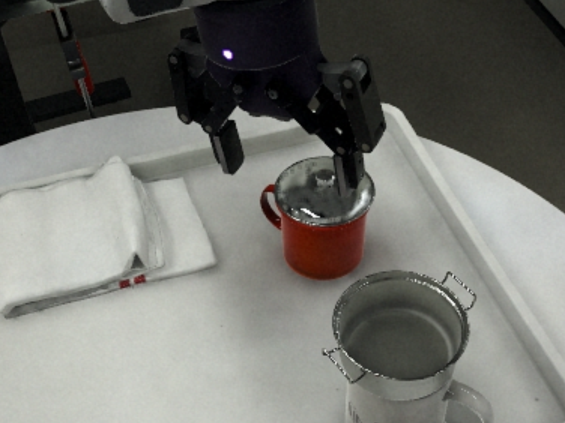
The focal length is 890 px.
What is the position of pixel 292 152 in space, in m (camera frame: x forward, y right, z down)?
(0.988, 0.011, -0.066)

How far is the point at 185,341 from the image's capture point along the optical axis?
0.805m

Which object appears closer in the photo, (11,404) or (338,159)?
(338,159)

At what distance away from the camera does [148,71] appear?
2.350 metres

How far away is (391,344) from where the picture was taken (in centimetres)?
67.7

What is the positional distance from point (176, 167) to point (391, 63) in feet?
4.855

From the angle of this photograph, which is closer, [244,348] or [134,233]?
[244,348]

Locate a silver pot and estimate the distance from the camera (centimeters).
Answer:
(386, 350), 67.3 centimeters

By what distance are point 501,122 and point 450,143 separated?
0.507ft

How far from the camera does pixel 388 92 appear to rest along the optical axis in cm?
225.8

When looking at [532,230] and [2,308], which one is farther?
[532,230]

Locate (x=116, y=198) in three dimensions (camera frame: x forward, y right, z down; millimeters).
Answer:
(890, -165, -13)

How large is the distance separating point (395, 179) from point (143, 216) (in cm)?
27.0

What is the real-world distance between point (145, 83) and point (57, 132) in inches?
51.60

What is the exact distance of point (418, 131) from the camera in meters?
2.147

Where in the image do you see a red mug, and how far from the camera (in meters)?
(316, 258), 0.827 meters

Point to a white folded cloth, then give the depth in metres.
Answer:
(135,227), 0.859 metres

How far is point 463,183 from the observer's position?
0.949 metres

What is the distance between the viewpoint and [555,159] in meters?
2.060

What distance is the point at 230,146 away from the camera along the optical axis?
2.083 feet
